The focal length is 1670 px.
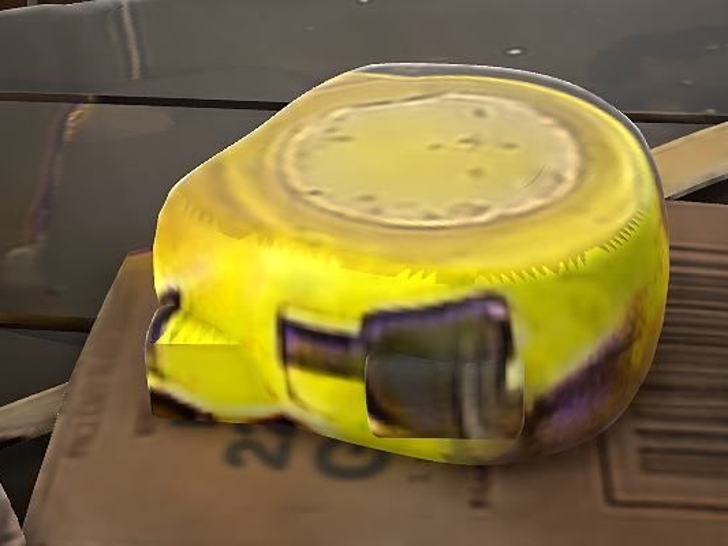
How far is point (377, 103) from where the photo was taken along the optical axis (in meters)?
0.292

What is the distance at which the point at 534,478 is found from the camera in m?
0.257

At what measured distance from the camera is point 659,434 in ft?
0.877

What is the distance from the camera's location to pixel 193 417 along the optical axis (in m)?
0.267

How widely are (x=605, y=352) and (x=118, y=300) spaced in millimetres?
93

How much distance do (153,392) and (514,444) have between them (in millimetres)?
58

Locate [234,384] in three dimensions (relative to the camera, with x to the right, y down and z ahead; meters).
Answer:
(-0.020, 0.018, 0.263)

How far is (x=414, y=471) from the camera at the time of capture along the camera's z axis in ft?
0.845

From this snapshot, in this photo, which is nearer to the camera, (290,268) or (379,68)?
(290,268)

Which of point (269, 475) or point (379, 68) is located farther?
point (379, 68)

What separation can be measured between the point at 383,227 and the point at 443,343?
0.022 metres

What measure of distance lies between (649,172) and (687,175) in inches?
2.99

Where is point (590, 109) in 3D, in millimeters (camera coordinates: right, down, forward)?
(39, -28, 288)

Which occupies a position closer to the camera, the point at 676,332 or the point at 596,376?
the point at 596,376

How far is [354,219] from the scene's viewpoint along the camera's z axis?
0.258 m

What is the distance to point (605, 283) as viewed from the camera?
251mm

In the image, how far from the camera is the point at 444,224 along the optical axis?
25.5 cm
